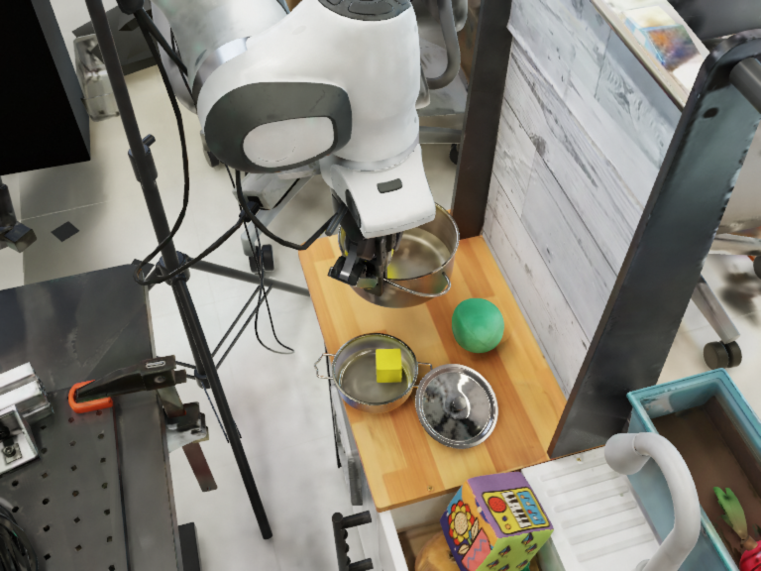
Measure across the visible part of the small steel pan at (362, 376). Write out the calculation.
Physical size: about 9.8 cm
Edge pixels: (344, 343), (406, 399)
Apparent size = sqrt((406 - 344)^2 + (399 - 343)^2) = 84 px
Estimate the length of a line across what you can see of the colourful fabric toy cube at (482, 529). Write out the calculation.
Physical size: about 10.7 cm
Edge pixels: (448, 547), (539, 501)
Apparent size = sqrt((539 - 448)^2 + (547 - 501)^2) = 102 px
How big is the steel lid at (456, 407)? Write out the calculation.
Physical size: about 9.8 cm
Edge pixels: (456, 364), (456, 449)
Apparent size = 449 - 364 = 85 px
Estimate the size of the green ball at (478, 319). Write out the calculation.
Physical size: about 6.4 cm
Edge pixels: (478, 298), (478, 352)
Apparent size = 352 - 298 = 54 px
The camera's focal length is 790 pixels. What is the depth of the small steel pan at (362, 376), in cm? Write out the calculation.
Depth = focal length * physical size / apparent size = 790 * 9.8 / 84 = 92.2 cm
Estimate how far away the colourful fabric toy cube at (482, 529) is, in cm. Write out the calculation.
Depth = focal length * physical size / apparent size = 790 * 10.7 / 102 = 82.9 cm
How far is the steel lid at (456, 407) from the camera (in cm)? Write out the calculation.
Depth = focal length * physical size / apparent size = 790 * 9.8 / 85 = 91.1 cm
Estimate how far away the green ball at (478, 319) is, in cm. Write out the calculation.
Depth = focal length * physical size / apparent size = 790 * 6.4 / 54 = 93.6 cm
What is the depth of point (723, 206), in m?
0.60
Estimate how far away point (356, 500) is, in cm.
110.3
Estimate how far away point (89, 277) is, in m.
0.86
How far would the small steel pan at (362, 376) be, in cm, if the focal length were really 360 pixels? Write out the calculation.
Depth = focal length * physical size / apparent size = 360 * 9.8 / 84 = 42.0 cm
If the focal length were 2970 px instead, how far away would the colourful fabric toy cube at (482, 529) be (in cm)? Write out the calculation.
Depth = focal length * physical size / apparent size = 2970 * 10.7 / 102 = 311.6 cm
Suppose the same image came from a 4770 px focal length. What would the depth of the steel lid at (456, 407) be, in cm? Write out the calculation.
Depth = focal length * physical size / apparent size = 4770 * 9.8 / 85 = 550.0 cm
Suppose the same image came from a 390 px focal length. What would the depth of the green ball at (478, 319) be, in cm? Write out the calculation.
Depth = focal length * physical size / apparent size = 390 * 6.4 / 54 = 46.2 cm
